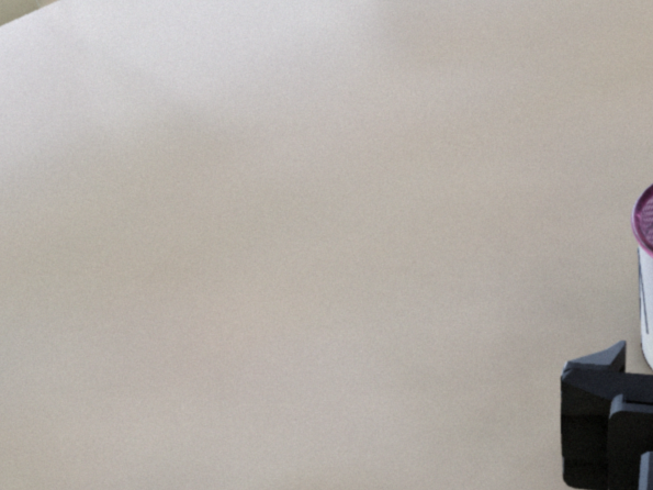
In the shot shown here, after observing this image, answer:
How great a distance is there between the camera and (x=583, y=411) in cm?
44.3

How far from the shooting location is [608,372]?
440 millimetres

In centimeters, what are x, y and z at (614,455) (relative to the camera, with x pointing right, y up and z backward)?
(12.2, -9.0, -42.7)

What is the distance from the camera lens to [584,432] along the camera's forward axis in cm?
45.2

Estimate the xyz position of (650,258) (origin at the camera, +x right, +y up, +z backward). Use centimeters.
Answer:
(16.3, -0.7, -51.0)

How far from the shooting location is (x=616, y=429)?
0.421m

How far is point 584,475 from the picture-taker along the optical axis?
47.0 cm

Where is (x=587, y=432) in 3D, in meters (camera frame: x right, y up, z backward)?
(0.117, -0.085, -0.452)

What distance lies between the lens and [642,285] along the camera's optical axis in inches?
21.07

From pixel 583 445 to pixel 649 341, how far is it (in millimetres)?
119

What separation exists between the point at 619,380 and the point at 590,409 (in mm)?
18

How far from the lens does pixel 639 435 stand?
1.374 ft

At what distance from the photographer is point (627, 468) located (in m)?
0.427

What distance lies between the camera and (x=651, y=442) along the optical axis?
0.418 meters
